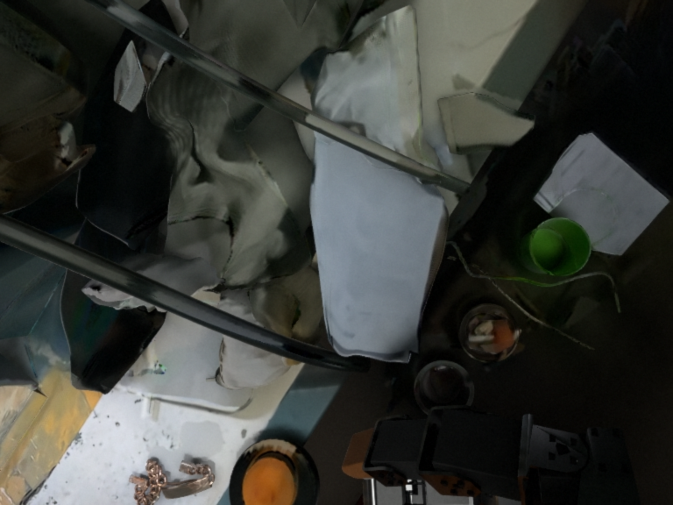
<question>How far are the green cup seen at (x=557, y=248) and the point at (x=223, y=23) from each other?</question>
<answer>62.7 centimeters</answer>
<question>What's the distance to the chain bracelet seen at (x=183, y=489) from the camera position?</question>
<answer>39.9 centimeters</answer>
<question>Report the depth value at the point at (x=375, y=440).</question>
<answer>30.6 centimeters</answer>
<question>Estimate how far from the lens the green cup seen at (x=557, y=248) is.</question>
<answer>76.6 centimeters</answer>
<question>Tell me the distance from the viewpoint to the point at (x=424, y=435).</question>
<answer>27.4 centimeters</answer>
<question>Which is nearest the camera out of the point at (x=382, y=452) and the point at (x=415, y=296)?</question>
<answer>the point at (x=382, y=452)</answer>
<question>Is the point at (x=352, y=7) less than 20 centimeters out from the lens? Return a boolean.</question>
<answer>false</answer>
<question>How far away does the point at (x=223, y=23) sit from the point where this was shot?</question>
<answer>35.8 centimeters</answer>
